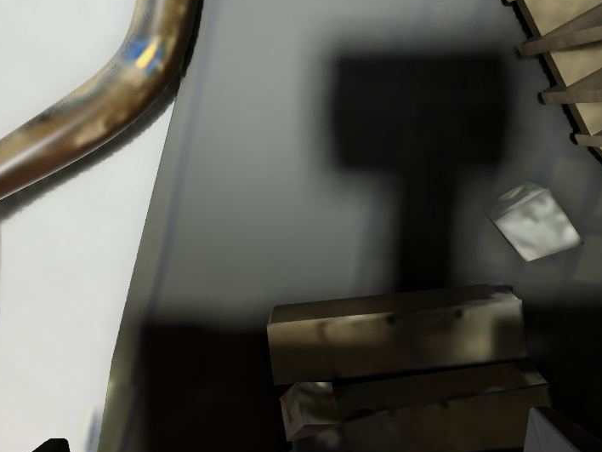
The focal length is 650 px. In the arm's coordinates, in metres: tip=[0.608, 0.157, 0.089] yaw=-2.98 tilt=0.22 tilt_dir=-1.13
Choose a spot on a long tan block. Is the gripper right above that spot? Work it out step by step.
Long tan block: at (326, 354)
Going straight down, the gripper lands at: (314, 295)
Error right in the picture ≈ 0.003 m
Error up in the picture ≈ -0.010 m
Picture right, in the arm's axes = (cos(yaw), sin(yaw)) = (cos(-2.98), sin(-2.98)) = (-0.987, -0.161)
Picture up, in the arm's axes = (-sin(yaw), cos(yaw)) = (0.161, -0.987)
Move = error right × picture right + error up × picture up = 0.003 × (-0.987, -0.161) + (-0.010) × (0.161, -0.987) = (-0.005, 0.009) m
Target = tip + move = (0.608, 0.157) + (-0.005, 0.009) = (0.603, 0.166) m
Length of the move = √((-0.005)² + 0.009²) = 0.010 m
Lined up (within 0.02 m)? 0.010 < 0.02, so yes
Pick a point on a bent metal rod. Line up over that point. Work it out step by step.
Bent metal rod: at (42, 149)
Going straight down, the gripper lands at: (314, 295)
Error right in the picture ≈ -0.060 m
Error up in the picture ≈ 0.046 m
Picture right, in the arm's axes = (cos(yaw), sin(yaw)) = (cos(-2.98), sin(-2.98)) = (-0.987, -0.161)
Picture up, in the arm's axes = (-sin(yaw), cos(yaw)) = (0.161, -0.987)
Move = error right × picture right + error up × picture up = -0.060 × (-0.987, -0.161) + 0.046 × (0.161, -0.987) = (0.067, -0.036) m
Target = tip + move = (0.608, 0.157) + (0.067, -0.036) = (0.675, 0.121) m
Length of the move = √(0.067² + (-0.036)²) = 0.076 m
Already lined up (within 0.02 m)? 0.076 ≥ 0.02, so no
